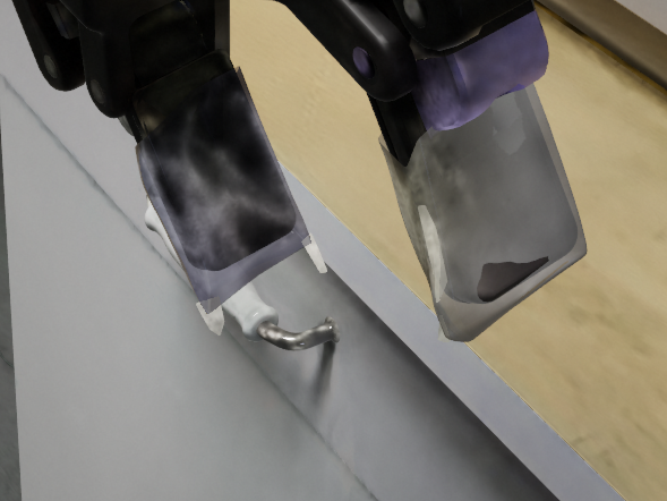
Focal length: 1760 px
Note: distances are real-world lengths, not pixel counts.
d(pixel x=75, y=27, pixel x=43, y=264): 80.3 cm
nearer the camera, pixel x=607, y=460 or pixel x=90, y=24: pixel x=90, y=24
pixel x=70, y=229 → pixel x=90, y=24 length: 75.5 cm
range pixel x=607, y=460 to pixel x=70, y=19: 35.4 cm
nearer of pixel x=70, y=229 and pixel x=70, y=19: pixel x=70, y=19
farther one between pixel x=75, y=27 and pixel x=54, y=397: pixel x=54, y=397
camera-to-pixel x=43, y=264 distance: 111.1 cm
